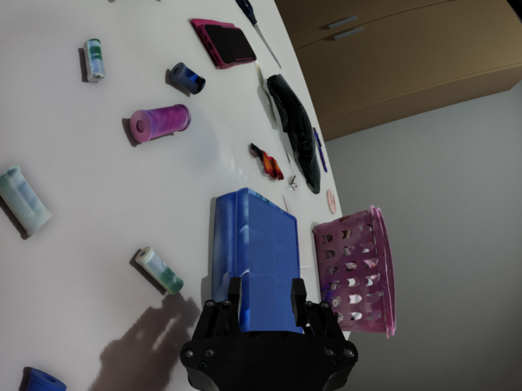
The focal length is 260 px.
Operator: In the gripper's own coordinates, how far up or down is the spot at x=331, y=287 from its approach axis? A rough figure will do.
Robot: down by 8in
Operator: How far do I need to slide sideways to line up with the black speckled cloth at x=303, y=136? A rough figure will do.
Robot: right by 3in
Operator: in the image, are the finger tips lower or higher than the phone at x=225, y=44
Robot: lower
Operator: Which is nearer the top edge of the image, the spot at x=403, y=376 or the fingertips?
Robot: the fingertips
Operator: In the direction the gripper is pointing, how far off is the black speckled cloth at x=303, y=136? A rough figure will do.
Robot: 13in
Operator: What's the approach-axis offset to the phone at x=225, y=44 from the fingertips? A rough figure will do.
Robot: 10in
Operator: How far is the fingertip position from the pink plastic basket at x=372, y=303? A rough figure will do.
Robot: 13in
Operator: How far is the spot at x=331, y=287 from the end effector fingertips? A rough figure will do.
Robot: 13in
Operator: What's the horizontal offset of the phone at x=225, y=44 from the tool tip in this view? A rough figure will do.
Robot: left by 2in
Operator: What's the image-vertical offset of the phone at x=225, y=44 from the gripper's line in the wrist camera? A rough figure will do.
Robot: up by 9in
